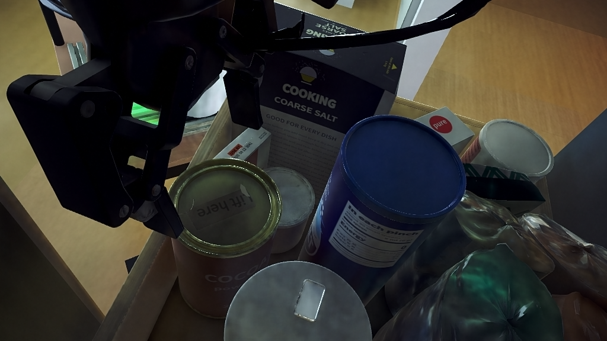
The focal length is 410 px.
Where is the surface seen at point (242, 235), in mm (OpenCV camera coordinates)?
(-40, 43, 265)

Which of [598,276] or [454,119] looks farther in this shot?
[454,119]

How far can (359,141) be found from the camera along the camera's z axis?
9.37 inches

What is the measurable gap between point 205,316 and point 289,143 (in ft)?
0.560

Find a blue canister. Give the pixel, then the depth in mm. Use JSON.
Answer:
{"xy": [371, 240], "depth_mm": 235}

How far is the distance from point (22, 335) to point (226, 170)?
15.3 cm

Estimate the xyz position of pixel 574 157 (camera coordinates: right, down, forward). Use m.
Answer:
(0.286, -0.014, 0.427)

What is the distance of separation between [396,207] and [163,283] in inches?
8.30

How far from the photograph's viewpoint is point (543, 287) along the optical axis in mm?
238

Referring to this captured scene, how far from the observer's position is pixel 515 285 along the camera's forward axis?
0.236 m

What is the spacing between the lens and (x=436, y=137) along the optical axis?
0.820 ft

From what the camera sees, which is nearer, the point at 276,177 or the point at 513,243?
the point at 513,243

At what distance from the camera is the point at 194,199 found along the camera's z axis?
275mm

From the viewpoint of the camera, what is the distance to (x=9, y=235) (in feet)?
0.638

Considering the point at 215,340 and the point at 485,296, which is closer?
the point at 485,296

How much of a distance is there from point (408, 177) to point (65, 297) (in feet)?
0.762

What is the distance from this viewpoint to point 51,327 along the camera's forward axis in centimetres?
25.9

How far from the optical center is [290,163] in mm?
402
